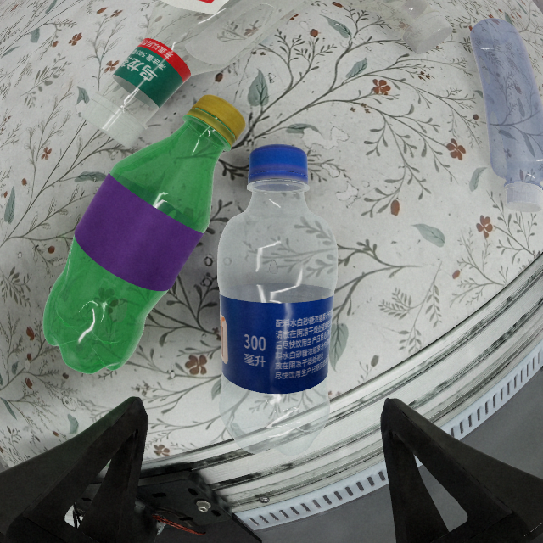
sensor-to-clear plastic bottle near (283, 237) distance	10.6 cm.
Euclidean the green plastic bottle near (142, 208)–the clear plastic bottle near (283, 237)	5.9 cm.
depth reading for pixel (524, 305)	17.4 cm.
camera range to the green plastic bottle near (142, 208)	10.1 cm.
